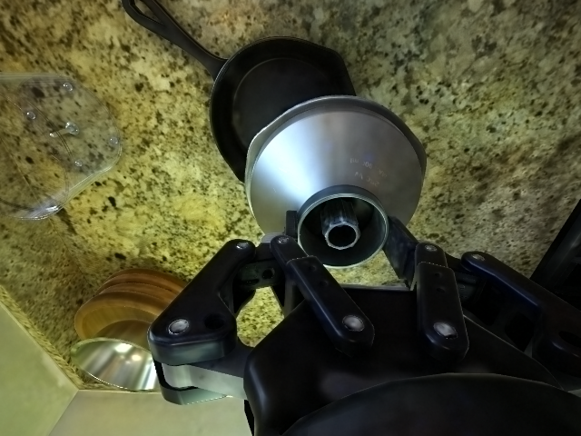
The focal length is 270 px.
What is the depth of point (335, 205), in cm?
17.1
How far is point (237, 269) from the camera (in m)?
0.105
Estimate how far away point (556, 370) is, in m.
0.078
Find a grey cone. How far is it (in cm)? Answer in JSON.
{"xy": [340, 158], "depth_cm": 15.8}
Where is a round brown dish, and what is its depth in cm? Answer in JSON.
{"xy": [113, 282], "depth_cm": 41.4}
